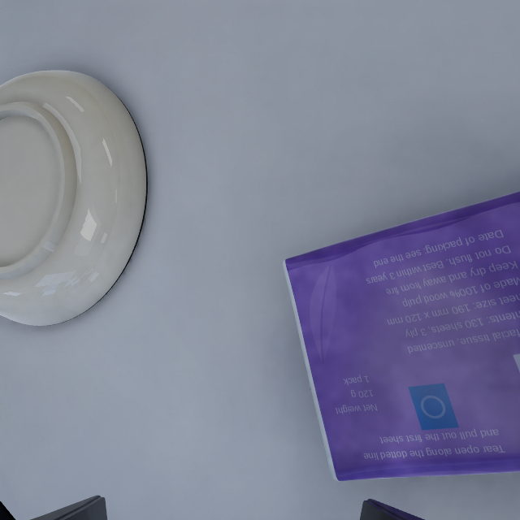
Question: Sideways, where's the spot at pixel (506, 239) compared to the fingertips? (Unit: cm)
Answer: Something like 9.6 cm right.

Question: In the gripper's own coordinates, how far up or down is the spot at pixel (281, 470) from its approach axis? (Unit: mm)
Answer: Move the gripper 92 mm down.

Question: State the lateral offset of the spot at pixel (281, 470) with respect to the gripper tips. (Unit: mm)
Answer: 22 mm right, roughly.

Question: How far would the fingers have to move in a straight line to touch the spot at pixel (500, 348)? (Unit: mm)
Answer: That's about 104 mm.

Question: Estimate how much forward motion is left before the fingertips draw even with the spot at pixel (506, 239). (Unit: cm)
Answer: Estimated 5.9 cm.

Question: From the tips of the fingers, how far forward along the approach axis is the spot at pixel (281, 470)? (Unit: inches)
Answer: It's 3.9 in.

